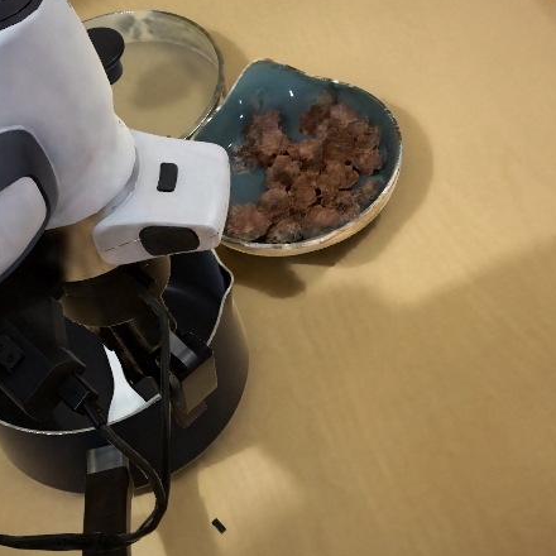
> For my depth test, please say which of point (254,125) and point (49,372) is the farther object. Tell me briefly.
Between point (254,125) and point (49,372), the one lying at greater depth is point (254,125).
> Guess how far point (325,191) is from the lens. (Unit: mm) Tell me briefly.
Point (325,191) sits 1174 mm from the camera.
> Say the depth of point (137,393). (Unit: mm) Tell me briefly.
The distance between the lens and point (137,393) is 1101 mm.
